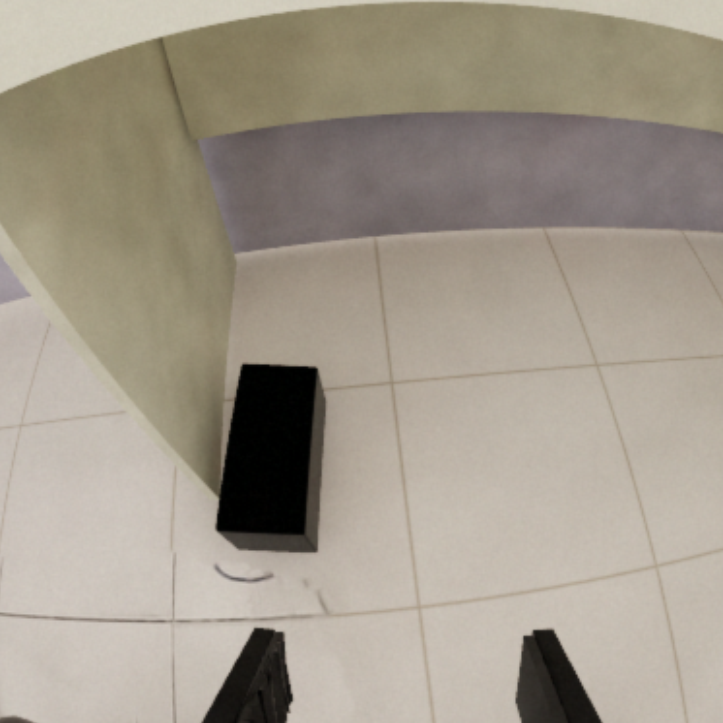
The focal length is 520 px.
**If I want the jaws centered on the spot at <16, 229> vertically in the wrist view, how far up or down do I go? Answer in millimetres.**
Should be 204 mm up.

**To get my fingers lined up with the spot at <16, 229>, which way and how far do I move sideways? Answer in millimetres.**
Maybe 325 mm to the left.

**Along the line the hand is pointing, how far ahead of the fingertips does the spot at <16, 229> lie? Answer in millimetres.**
Roughly 213 mm.

